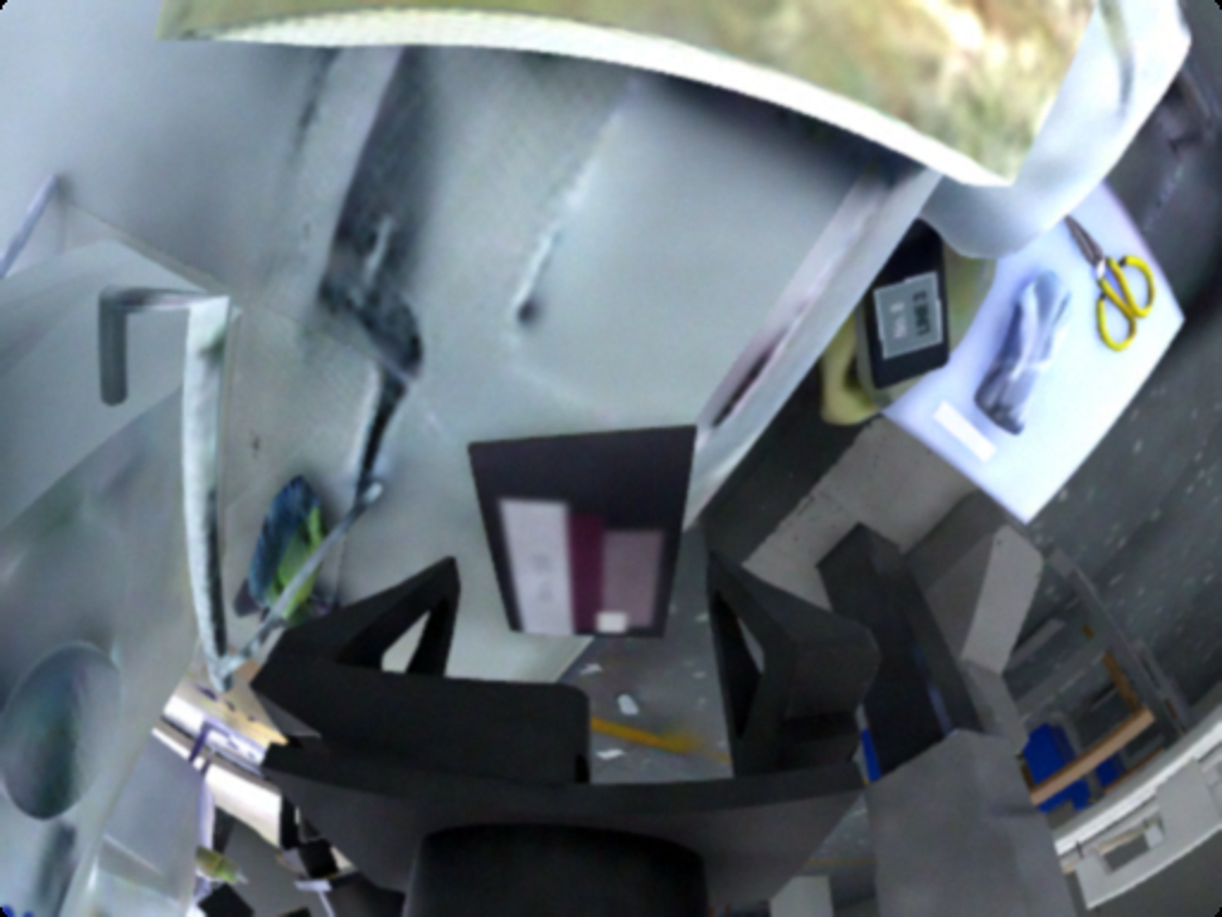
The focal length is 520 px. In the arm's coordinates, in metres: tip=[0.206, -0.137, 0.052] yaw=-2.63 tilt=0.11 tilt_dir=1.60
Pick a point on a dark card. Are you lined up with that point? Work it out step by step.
Dark card: pixel (595, 533)
Going straight down, the gripper lands at: (583, 549)
Offset right in the image ~ 0.004 m
Offset up in the image ~ 0.007 m
Image right, in the arm's axes = (cos(yaw), sin(yaw)) = (cos(-2.63), sin(-2.63)) = (-0.872, -0.490)
Image up, in the arm's axes = (-sin(yaw), cos(yaw)) = (0.490, -0.872)
Move = offset right * image right + offset up * image up = 0.004 * (-0.872, -0.490) + 0.007 * (0.490, -0.872) = (0.000, -0.008) m
Goal = tip + move = (0.206, -0.137) + (0.000, -0.008) = (0.206, -0.145) m
Length of the move = sqrt(0.000**2 + (-0.008)**2) = 0.008 m
Lined up (within 0.02 m)? 0.008 < 0.02, so yes
